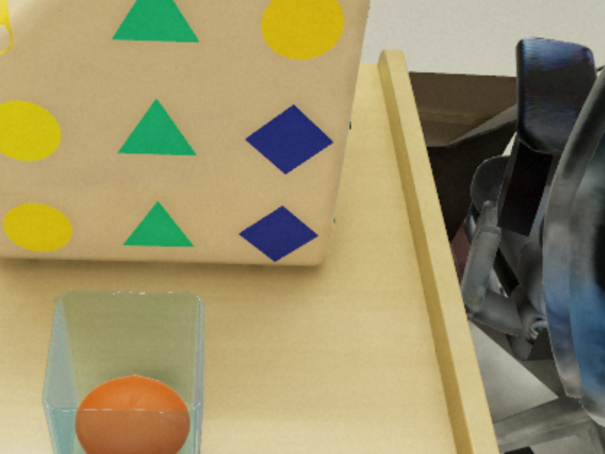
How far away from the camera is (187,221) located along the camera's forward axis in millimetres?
475

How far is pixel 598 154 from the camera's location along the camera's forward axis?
0.967m

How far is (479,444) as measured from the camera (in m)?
0.416

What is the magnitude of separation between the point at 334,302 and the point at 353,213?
0.224 feet

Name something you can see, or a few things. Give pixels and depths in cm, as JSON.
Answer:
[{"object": "patterned beige block", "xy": [166, 48], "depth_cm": 40.5}, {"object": "transparent container", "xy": [96, 337], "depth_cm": 40.0}]

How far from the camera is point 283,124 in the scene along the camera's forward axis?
43.5cm

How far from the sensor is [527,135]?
1017 mm

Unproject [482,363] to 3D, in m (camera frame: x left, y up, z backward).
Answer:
(-0.324, -0.251, -1.773)

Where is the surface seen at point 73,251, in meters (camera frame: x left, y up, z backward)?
(0.119, -0.013, -0.485)

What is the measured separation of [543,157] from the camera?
3.711ft

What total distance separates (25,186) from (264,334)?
13.7 cm

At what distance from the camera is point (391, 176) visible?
1.865 ft

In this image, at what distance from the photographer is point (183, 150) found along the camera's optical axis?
44.2 centimetres
